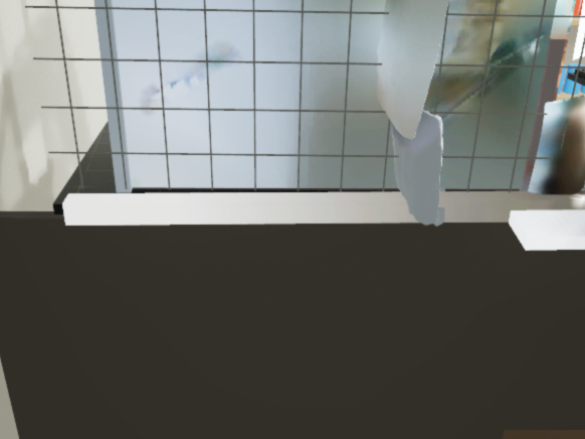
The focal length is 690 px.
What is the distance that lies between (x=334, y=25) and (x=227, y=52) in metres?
0.124

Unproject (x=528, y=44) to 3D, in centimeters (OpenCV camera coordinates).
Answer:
(27.1, -20.1, 79.1)

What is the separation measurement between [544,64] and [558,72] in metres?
0.019

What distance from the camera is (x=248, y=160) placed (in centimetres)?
84.7

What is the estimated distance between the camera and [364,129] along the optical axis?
833 mm

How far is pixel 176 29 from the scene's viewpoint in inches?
30.42

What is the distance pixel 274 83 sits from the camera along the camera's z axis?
804mm

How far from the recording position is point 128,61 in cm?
78.7

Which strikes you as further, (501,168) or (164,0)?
(501,168)

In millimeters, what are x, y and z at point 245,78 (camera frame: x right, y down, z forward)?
(-54, -164, 800)

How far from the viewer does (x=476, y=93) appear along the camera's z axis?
32.13 inches

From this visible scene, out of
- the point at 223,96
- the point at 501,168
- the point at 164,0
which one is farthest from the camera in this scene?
the point at 501,168

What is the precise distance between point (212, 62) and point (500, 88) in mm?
339

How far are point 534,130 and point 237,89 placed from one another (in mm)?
362

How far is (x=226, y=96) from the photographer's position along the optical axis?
809 millimetres

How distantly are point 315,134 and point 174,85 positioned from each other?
0.176 meters

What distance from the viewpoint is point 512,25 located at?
0.781 m

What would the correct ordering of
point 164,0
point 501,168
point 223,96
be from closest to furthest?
point 164,0 → point 223,96 → point 501,168

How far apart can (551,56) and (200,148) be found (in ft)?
1.394

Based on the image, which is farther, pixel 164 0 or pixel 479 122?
pixel 479 122

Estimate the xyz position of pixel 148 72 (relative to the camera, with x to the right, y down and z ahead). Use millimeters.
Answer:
(-166, -168, 794)

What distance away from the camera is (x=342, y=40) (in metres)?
0.784
